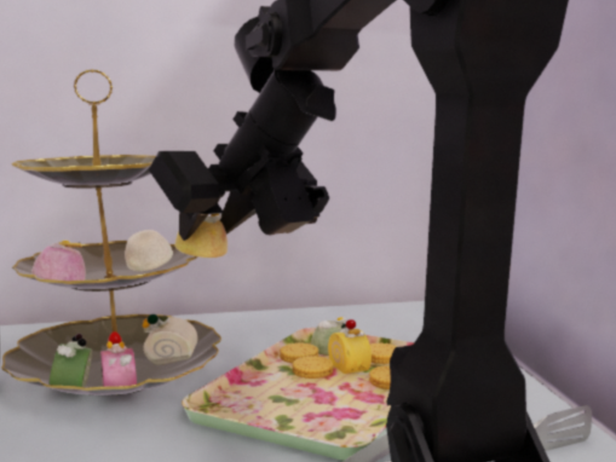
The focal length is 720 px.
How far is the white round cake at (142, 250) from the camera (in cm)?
84.5
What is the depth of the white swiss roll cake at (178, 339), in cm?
84.7
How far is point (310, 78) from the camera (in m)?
0.639
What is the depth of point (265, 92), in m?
0.649
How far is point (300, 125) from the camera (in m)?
0.653
